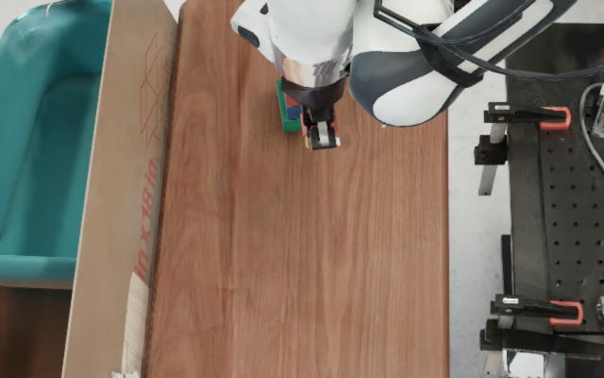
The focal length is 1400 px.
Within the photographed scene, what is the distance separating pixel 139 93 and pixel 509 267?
947mm

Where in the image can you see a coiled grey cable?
(584, 96)

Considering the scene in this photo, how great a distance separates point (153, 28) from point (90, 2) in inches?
4.63

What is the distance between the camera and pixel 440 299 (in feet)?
5.351

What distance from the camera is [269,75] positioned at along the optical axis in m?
1.778

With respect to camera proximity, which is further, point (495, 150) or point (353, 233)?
point (495, 150)

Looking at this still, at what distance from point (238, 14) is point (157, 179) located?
36.4cm

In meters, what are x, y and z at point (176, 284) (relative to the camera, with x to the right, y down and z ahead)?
(-0.148, 0.113, 1.649)

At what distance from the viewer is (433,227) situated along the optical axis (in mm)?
1674

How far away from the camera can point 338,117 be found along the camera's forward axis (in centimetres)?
174.7

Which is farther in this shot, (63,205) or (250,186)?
(63,205)

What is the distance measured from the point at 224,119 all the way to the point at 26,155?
31.2cm

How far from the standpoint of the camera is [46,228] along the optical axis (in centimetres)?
183.5

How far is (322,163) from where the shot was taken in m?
1.717

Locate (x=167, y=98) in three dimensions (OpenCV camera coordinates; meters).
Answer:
(-0.172, -0.115, 1.796)

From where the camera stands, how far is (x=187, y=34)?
1.810 m

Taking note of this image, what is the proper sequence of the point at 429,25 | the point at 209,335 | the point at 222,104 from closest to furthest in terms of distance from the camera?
the point at 429,25 < the point at 209,335 < the point at 222,104

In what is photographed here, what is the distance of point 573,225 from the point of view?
67.15 inches
